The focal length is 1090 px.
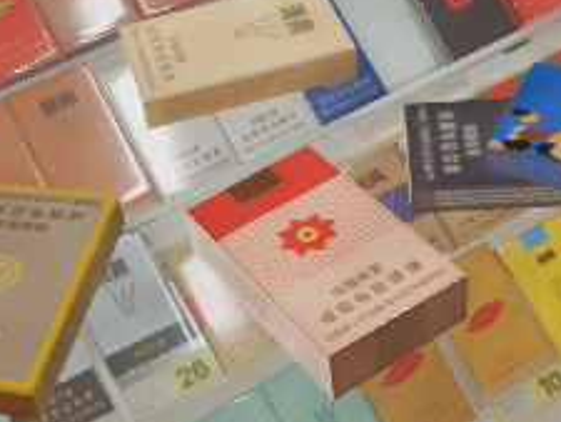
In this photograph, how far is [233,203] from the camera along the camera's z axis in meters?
0.376

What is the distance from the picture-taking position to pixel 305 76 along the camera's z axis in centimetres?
45.0

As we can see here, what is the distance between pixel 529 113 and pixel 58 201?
171mm

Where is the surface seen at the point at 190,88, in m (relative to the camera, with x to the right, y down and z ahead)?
(-0.036, -0.049, 0.439)

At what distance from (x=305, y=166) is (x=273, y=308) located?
0.063 metres

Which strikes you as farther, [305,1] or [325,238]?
[305,1]

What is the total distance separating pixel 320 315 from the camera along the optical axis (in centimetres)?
33.5

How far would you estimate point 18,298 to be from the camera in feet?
1.188

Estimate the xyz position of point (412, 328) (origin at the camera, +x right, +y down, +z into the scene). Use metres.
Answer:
(0.041, 0.036, 0.340)

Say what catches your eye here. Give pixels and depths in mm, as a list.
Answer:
- beige cigarette pack (218,43): 459 mm
- gold edged cigarette pack (6,253): 379 mm

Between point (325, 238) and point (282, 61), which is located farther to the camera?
point (282, 61)

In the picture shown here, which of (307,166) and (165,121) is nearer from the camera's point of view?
(307,166)

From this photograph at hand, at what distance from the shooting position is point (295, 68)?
0.446 m

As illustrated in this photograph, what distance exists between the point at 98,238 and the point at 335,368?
0.339 ft

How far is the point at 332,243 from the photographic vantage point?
1.172ft

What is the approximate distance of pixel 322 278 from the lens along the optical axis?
0.346 metres

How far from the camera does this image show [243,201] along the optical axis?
1.236 ft

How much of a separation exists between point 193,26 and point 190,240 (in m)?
0.122
